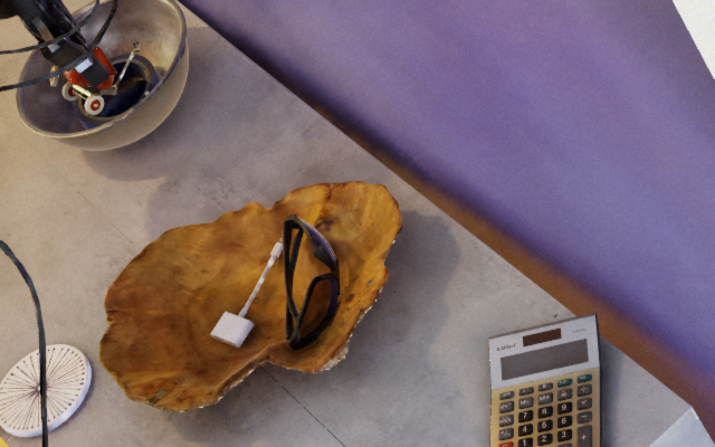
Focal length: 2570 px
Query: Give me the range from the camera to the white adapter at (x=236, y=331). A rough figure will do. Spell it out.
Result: two hundred thirty-eight centimetres
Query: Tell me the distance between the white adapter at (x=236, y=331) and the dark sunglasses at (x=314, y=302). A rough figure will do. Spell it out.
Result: eleven centimetres
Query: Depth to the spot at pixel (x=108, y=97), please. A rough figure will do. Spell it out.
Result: two hundred seventy-one centimetres
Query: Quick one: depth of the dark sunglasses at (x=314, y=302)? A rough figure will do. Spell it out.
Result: two hundred thirty centimetres
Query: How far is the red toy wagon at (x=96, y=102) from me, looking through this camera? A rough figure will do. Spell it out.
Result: two hundred fifty-seven centimetres
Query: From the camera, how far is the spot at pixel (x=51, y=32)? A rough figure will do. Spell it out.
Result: two hundred forty-nine centimetres
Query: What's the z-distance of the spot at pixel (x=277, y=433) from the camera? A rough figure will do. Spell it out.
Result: two hundred thirty centimetres
